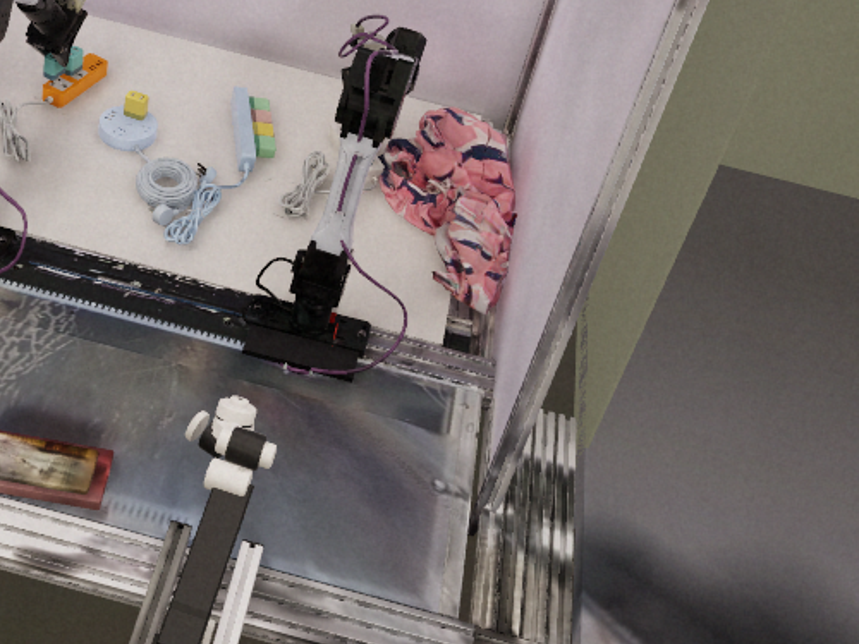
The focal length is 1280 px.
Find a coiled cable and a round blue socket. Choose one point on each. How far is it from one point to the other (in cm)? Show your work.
Coiled cable: at (181, 198), depth ≈ 226.4 cm
Round blue socket: at (110, 133), depth ≈ 237.8 cm
Offset in the image plane ≈ 18.5 cm
Depth offset = 237.8 - 226.4 = 11.4 cm
Distance = √(offset in the image plane² + depth offset²) = √(18.5² + 11.4²) = 21.7 cm
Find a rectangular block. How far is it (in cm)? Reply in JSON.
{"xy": [59, 474], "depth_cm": 174.5}
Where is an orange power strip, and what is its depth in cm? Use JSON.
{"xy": [50, 91], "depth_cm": 244.6}
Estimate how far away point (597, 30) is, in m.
1.931
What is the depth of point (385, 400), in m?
2.002
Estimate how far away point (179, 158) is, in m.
2.400
